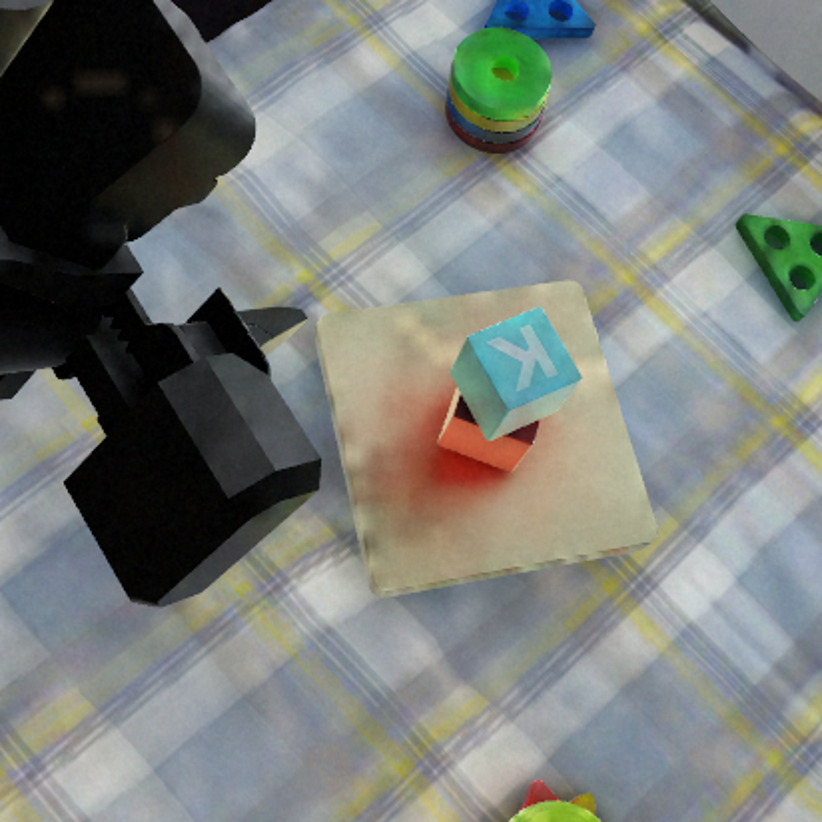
Question: Distance from camera: which is greater, the blue block near (497, 370) or the green triangle near (785, 230)?
Answer: the green triangle

Question: Would the blue block near (497, 370) go between two walls 3 inches apart?
Answer: yes

